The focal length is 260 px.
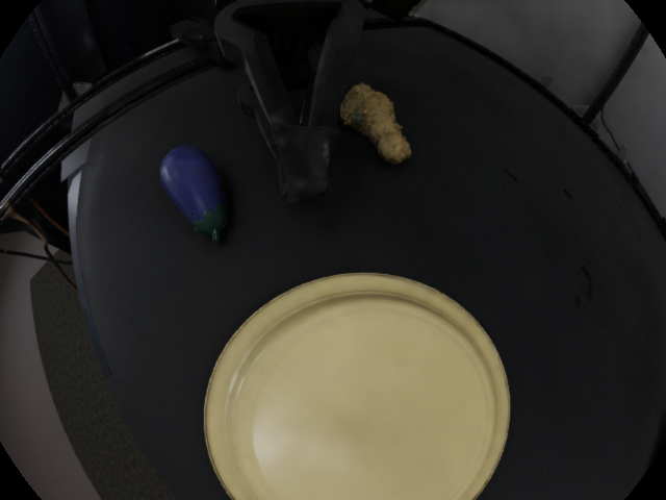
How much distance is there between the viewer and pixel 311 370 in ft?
0.38

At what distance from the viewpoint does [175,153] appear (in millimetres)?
144

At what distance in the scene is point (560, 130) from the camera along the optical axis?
11.31 inches

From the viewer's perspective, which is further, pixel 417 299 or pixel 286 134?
pixel 417 299

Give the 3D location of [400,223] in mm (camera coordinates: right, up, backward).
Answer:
(46, 18, -176)

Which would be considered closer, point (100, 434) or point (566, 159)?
point (566, 159)

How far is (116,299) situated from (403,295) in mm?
190

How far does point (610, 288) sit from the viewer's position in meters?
0.17

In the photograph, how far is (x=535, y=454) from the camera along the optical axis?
0.343 ft

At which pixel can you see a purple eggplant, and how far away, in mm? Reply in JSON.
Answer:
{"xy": [193, 182], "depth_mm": 141}

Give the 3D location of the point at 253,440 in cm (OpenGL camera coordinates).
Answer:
(-3.8, -9.0, -9.9)

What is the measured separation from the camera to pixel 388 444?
0.10 m

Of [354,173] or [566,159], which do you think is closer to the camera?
[354,173]

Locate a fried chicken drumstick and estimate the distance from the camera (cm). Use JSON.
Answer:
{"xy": [386, 134], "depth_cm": 18.7}

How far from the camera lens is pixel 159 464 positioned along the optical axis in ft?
0.31

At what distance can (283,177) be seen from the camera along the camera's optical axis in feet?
0.46

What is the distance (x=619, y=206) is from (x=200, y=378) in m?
0.54

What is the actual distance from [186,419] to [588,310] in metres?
0.32

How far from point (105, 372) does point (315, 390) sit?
14.0 cm
